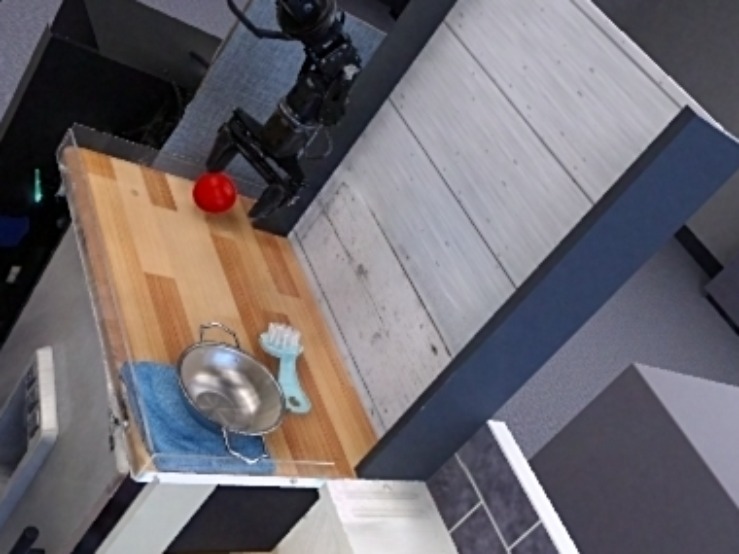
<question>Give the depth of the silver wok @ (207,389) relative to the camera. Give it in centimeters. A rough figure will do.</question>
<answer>~69 centimetres</answer>
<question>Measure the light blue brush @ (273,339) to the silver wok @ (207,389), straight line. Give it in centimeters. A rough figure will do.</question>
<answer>~11 centimetres</answer>
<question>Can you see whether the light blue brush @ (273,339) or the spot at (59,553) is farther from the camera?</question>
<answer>the light blue brush @ (273,339)</answer>
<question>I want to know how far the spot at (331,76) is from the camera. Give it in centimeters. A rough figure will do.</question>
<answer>~73 centimetres</answer>
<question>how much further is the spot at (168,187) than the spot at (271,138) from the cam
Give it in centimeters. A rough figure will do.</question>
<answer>~13 centimetres</answer>
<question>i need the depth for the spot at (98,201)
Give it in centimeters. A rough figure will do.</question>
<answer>~81 centimetres</answer>
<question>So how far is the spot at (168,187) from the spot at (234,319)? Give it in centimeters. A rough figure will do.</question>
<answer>~19 centimetres</answer>
